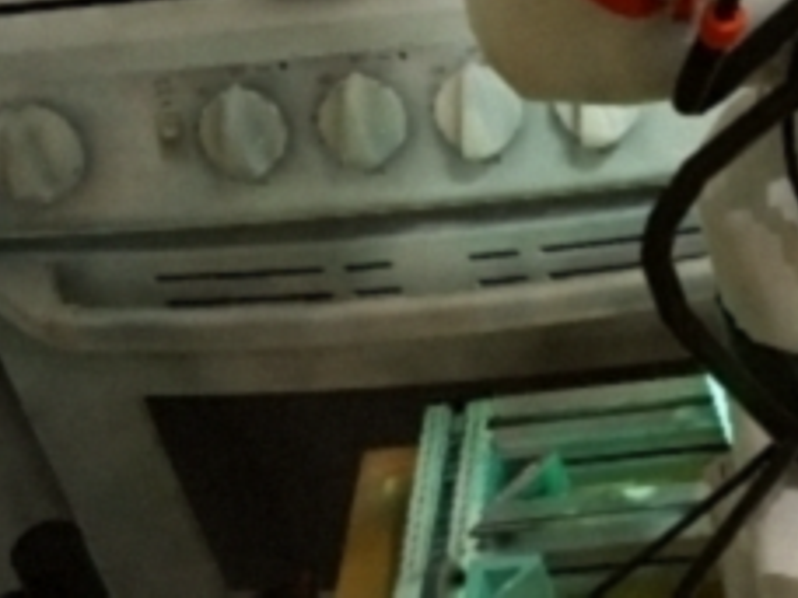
1. Looking at the picture, what's the actual width of the knob at (243, 124)? [metres]
Around 0.05 meters
2. Estimate depth: the knob at (243, 124). [metres]
Around 2.00 meters
